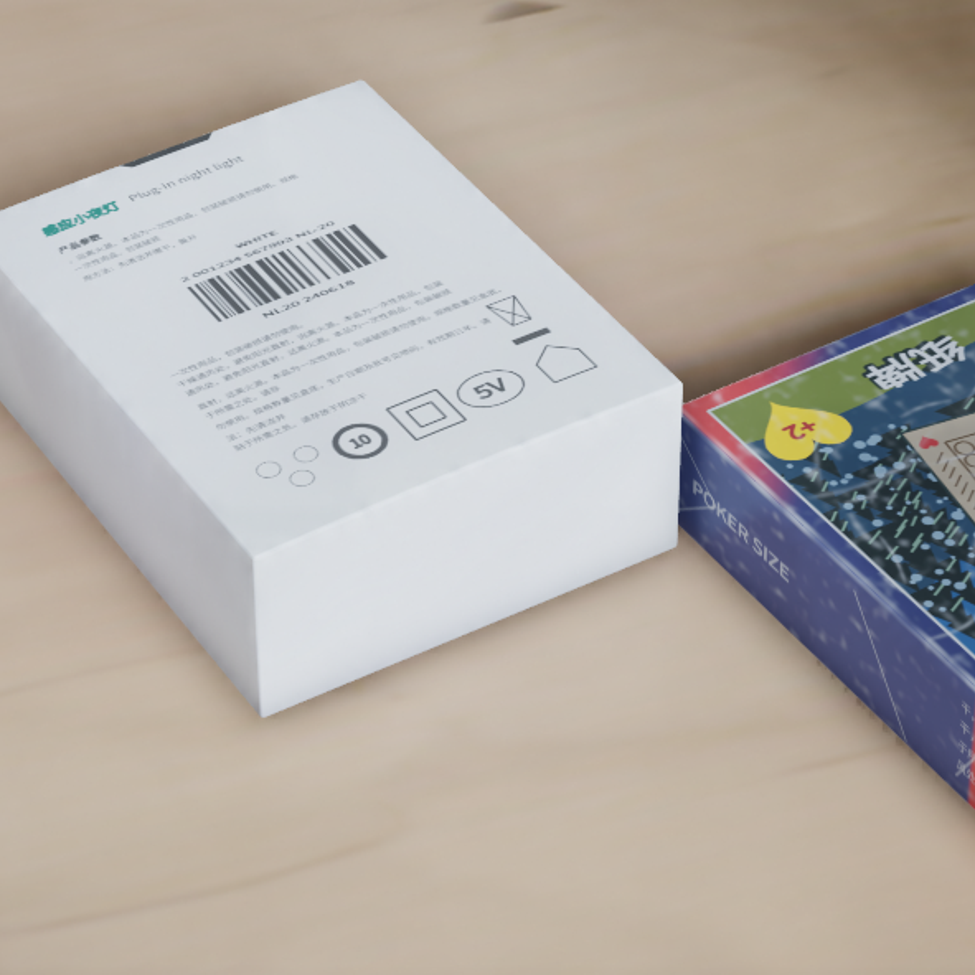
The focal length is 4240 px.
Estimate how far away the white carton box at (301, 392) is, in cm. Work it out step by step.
Real span: about 6.7 cm
Opposite edges: (72, 488), (574, 280)
Span in pixels = sqrt((574 - 72)^2 + (488 - 280)^2) = 543 px
Distance from the camera = focal length * real span / span in pixels = 4240 * 6.7 / 543 = 52.3 cm
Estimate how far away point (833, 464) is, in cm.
50.3
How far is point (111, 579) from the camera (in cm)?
51.8
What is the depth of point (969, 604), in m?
0.48
